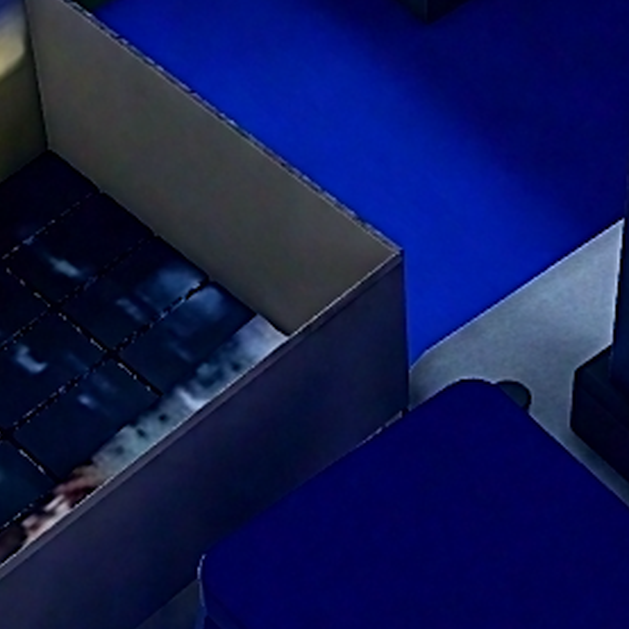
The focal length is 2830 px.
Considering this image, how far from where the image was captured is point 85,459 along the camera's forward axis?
2.502 metres

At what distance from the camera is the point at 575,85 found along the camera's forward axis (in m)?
2.988

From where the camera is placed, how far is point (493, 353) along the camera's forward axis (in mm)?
2533

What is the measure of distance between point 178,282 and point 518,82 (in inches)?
21.43

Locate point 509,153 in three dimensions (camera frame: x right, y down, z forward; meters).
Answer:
(0.200, -0.165, 2.932)

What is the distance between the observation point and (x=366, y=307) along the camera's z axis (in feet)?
7.652

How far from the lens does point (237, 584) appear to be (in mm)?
2086

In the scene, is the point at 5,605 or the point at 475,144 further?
the point at 475,144

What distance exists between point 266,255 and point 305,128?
469mm

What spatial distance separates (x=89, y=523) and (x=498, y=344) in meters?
0.499

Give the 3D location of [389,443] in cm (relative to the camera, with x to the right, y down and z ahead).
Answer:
(5.7, 9.9, 216.2)

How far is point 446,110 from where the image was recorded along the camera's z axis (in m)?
2.972

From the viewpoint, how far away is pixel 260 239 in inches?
98.73

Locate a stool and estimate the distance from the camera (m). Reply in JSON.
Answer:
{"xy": [430, 564], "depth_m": 2.093}

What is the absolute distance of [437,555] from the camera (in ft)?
6.882

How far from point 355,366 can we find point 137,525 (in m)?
0.246
